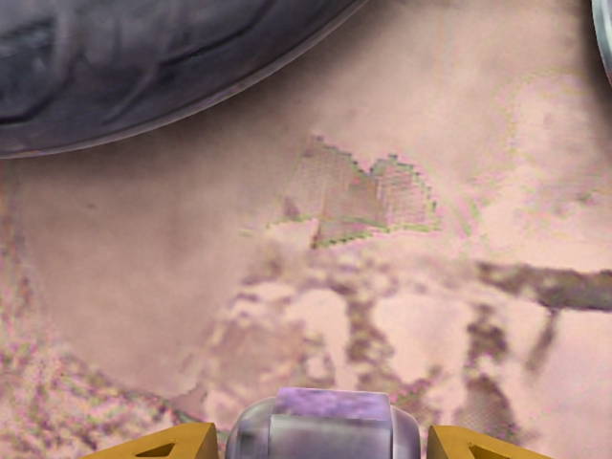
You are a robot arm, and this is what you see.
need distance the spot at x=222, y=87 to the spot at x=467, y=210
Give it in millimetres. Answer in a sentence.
The spot at x=222, y=87 and the spot at x=467, y=210 sit about 92 mm from each other.
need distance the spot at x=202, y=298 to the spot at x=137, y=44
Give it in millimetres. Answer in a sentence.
The spot at x=202, y=298 and the spot at x=137, y=44 sit about 98 mm from each other.
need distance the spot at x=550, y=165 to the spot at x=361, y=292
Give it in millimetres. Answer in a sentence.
The spot at x=550, y=165 and the spot at x=361, y=292 sit about 76 mm from each other.
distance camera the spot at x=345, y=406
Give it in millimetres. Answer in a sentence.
Relative to the camera, the spot at x=345, y=406 sits at a depth of 86 mm.
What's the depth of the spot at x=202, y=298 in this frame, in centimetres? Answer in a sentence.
The spot at x=202, y=298 appears at a camera distance of 19.4 cm.
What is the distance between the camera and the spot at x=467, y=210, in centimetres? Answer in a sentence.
The depth of the spot at x=467, y=210 is 18.8 cm.
